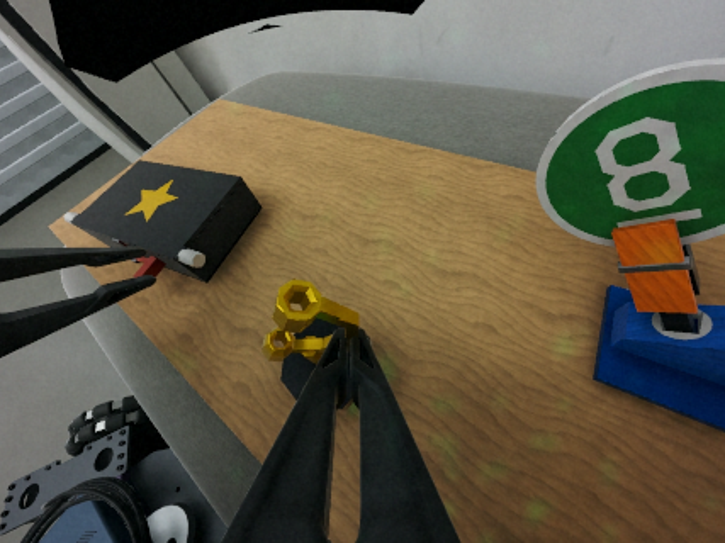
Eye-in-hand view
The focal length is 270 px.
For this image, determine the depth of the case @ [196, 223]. 198 millimeters
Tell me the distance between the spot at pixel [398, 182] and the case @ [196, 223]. 165 millimeters
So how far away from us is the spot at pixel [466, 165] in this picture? 232 millimeters
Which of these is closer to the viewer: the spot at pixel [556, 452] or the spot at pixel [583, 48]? the spot at pixel [556, 452]
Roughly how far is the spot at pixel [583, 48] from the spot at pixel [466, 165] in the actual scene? 301 millimeters
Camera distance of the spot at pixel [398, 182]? 236 millimeters
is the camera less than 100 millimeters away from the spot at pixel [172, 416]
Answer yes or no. no
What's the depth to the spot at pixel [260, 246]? 226 millimeters
